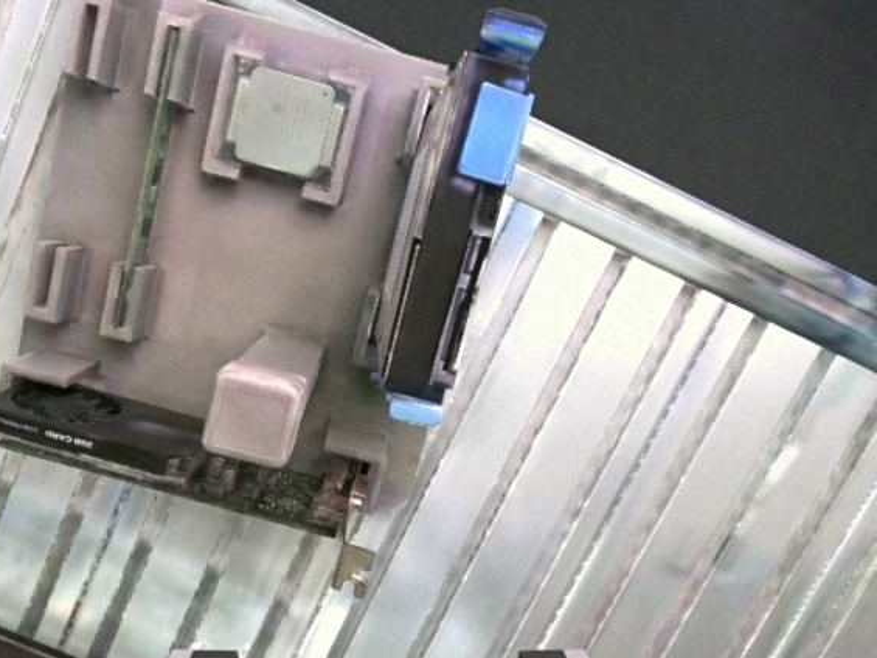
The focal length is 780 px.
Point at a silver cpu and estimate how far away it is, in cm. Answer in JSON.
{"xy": [298, 109], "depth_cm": 35.3}
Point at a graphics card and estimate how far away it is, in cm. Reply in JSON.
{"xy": [193, 472], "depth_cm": 33.4}
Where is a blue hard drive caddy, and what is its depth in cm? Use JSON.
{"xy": [478, 176], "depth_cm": 22.3}
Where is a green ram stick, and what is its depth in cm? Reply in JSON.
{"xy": [160, 138], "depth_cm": 35.2}
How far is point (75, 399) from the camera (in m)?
0.353
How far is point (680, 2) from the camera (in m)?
1.148
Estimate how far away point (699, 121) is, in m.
1.179
